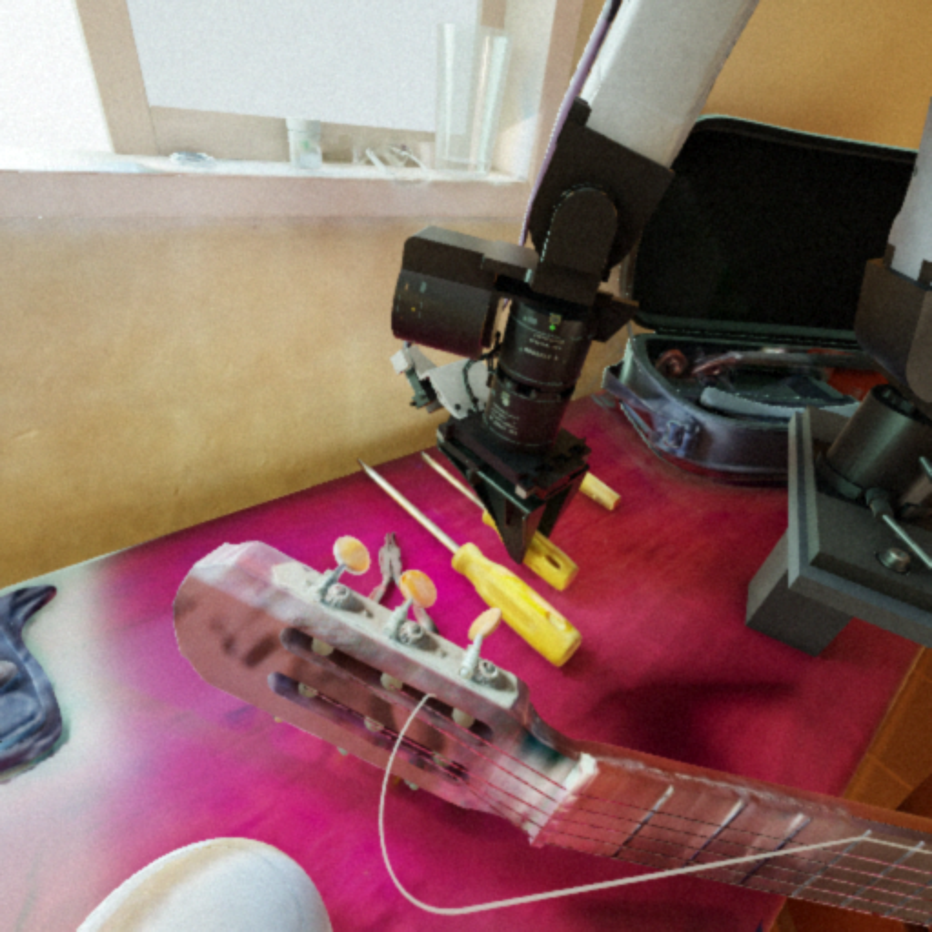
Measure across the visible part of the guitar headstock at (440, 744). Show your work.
Actual span ≈ 34.4 cm
Opposite edges: (176, 636), (839, 908)
Apparent span = √((839 − 176)² + (908 − 636)²) = 717 px
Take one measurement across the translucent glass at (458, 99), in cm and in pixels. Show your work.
Actual span ≈ 6.3 cm
Opposite edges: (435, 99), (502, 101)
Apparent span = √((502 − 435)² + (101 − 99)²) = 67 px
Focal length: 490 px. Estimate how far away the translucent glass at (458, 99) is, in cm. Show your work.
Distance from the camera = focal length × actual span ÷ apparent span = 490 × 6.3 ÷ 67 = 46.1 cm
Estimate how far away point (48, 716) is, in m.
0.28
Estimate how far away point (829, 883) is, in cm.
23.4
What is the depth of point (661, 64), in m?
0.22
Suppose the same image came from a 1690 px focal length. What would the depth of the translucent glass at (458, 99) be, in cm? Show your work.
Distance from the camera = focal length × actual span ÷ apparent span = 1690 × 6.3 ÷ 67 = 158.9 cm
